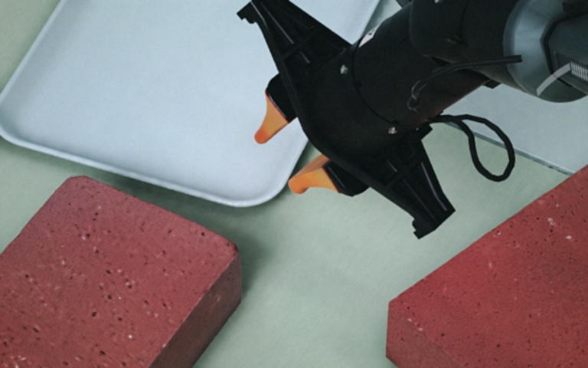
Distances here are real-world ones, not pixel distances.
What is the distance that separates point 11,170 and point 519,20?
46.9 centimetres

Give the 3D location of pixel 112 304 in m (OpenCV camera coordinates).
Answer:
(-0.102, 0.068, 1.275)

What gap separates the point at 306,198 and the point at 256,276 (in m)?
0.069

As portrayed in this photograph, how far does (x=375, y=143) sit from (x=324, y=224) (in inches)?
6.08

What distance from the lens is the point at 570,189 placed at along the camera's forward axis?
4.363ft

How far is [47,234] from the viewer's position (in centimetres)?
131.0

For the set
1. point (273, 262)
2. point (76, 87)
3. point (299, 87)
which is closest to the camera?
point (299, 87)

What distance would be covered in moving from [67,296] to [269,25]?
0.191 metres

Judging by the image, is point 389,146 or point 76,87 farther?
point 76,87

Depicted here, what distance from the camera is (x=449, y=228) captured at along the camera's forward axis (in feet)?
4.521

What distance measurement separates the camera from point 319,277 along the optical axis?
4.437 feet

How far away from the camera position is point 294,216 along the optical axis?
4.542 ft

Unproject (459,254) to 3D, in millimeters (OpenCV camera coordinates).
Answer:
(95, 40, 1297)

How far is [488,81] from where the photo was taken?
46.14 inches

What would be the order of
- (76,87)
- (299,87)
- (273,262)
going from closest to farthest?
(299,87), (273,262), (76,87)

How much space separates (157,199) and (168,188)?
0.011 metres

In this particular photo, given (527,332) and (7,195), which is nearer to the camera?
(527,332)

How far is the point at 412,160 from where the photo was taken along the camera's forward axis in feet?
4.169

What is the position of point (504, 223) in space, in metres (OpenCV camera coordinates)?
(0.122, 0.023, 1.312)

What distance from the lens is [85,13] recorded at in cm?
149.9

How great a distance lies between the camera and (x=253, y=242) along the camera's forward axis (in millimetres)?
1370

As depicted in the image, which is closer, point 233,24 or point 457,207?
point 457,207

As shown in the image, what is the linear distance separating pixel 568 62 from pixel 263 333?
0.374m
